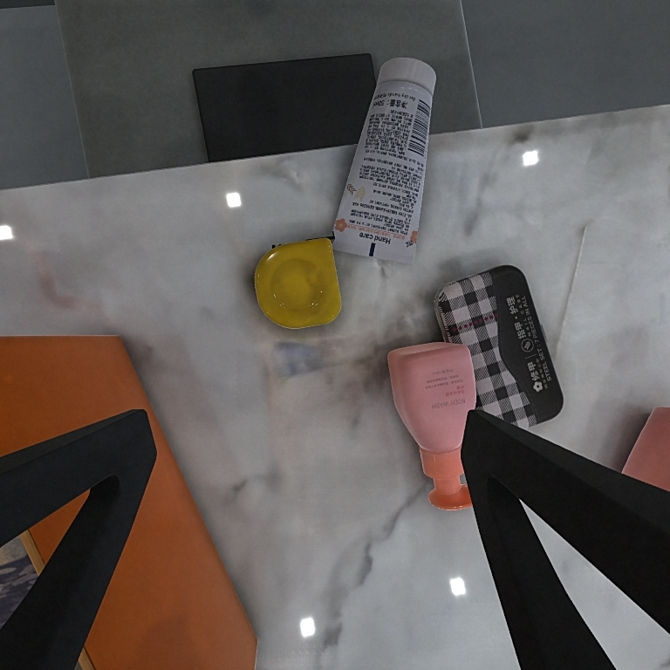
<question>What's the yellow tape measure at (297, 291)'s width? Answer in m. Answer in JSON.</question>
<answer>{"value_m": 0.046}</answer>
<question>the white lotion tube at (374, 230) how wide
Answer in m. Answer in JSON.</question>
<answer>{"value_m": 0.044}</answer>
